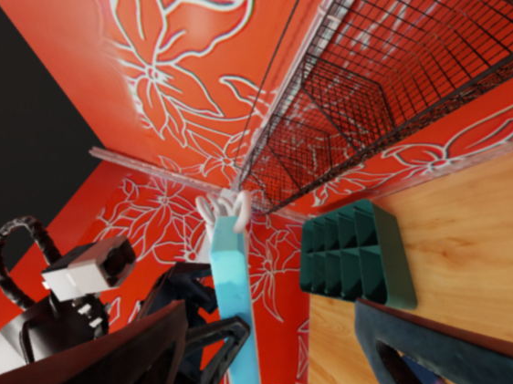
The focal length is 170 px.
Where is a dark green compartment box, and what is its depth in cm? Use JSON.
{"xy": [373, 265], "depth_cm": 40.0}
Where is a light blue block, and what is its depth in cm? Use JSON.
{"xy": [227, 230], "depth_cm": 13.0}
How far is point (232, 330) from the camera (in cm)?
11.8
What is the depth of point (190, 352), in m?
0.11
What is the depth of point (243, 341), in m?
0.12
